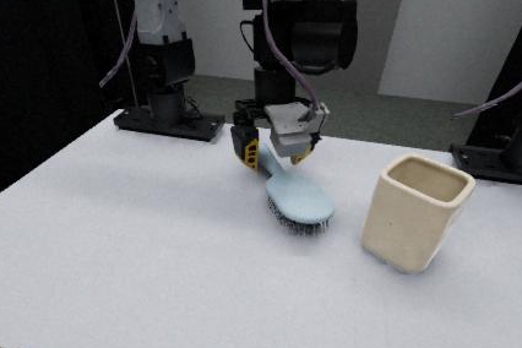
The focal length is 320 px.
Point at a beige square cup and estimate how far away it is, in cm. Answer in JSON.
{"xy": [429, 213], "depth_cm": 31.3}
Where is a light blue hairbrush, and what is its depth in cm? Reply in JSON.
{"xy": [310, 205], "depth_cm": 38.6}
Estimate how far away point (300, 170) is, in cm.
53.4
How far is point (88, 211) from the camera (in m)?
0.43
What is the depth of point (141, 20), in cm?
48.9
